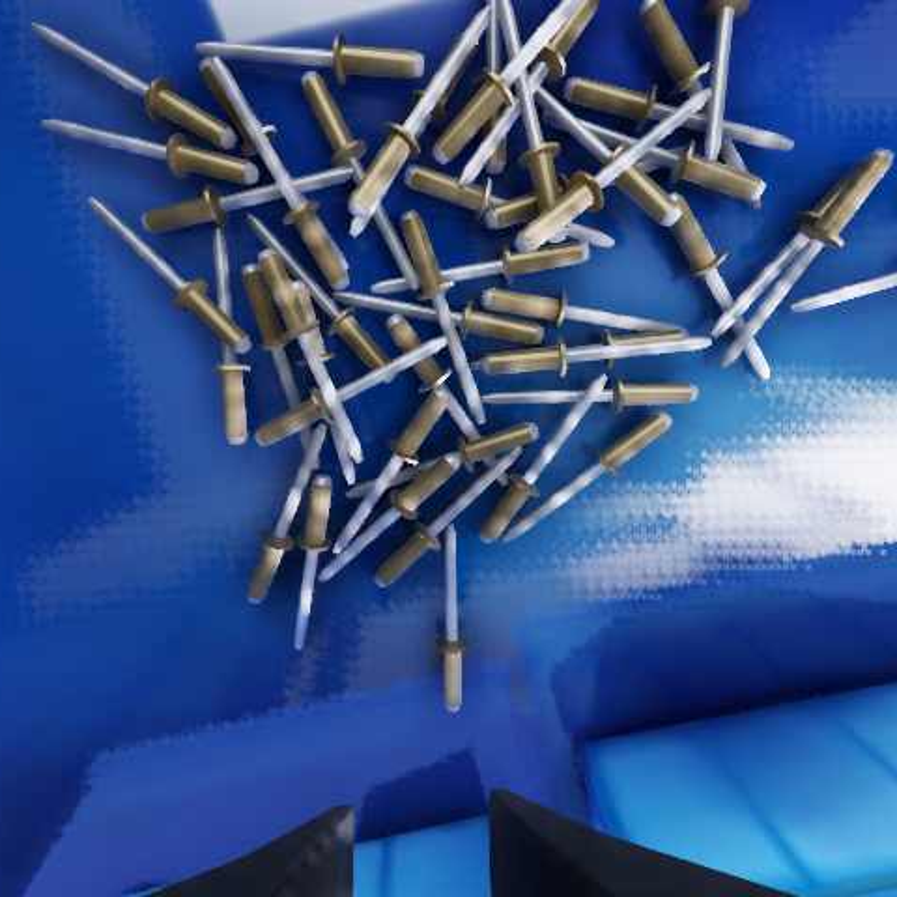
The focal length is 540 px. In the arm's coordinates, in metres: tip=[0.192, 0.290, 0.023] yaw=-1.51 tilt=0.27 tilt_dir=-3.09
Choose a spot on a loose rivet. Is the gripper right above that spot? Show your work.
Loose rivet: pixel (296, 322)
Going straight down, the gripper lands at: (421, 674)
Offset right in the image ≈ -0.022 m
Offset up in the image ≈ 0.079 m
Image right, in the arm's axes = (cos(yaw), sin(yaw)) = (cos(-1.51), sin(-1.51)) = (0.061, -0.998)
Image up, in the arm's axes = (-sin(yaw), cos(yaw)) = (0.998, 0.061)
Move = offset right × image right + offset up × image up = -0.022 × (0.061, -0.998) + 0.079 × (0.998, 0.061) = (0.077, 0.027) m
Target = tip + move = (0.192, 0.290) + (0.077, 0.027) = (0.269, 0.317) m
Length of the move = √(0.077² + 0.027²) = 0.082 m
Lined up (within 0.02 m)? 0.082 ≥ 0.02, so no
